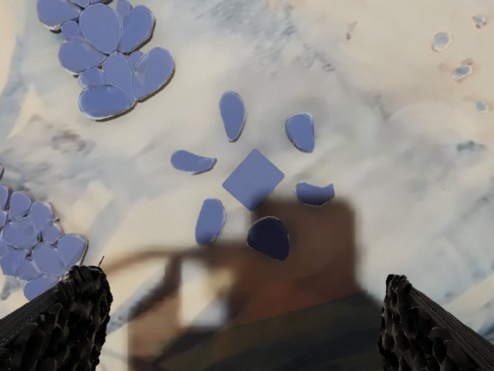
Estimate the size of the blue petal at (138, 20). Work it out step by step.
Physical size ≈ 1.9 cm
Opposite edges: (132, 50), (142, 4)
Size in pixels = sqrt((142 - 132)^2 + (50 - 4)^2) = 47 px
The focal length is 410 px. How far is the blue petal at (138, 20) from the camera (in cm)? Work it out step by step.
Distance = focal length * physical size / size in pixels = 410 * 1.9 / 47 = 16.6 cm
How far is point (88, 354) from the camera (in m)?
0.089
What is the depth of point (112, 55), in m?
0.170
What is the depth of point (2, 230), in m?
0.182
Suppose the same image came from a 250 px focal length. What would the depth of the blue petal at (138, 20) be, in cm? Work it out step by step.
Distance = focal length * physical size / size in pixels = 250 * 1.9 / 47 = 10.1 cm
